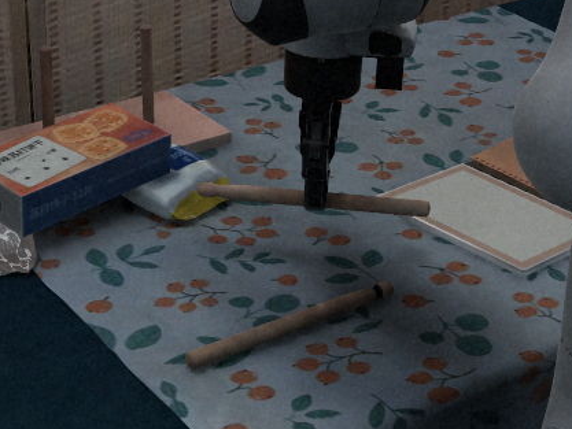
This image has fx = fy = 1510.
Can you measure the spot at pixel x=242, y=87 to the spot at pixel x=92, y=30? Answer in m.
0.23
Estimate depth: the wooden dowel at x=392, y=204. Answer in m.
1.51
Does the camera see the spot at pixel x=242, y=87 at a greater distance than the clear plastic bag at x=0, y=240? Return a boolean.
true
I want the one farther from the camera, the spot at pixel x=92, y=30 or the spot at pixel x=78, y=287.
spot at pixel x=92, y=30
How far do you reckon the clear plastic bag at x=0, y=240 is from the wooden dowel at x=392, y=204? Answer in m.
0.39
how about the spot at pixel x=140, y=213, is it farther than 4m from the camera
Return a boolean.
false
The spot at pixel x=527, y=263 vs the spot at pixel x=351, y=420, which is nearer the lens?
spot at pixel x=351, y=420
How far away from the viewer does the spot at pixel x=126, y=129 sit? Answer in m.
1.61
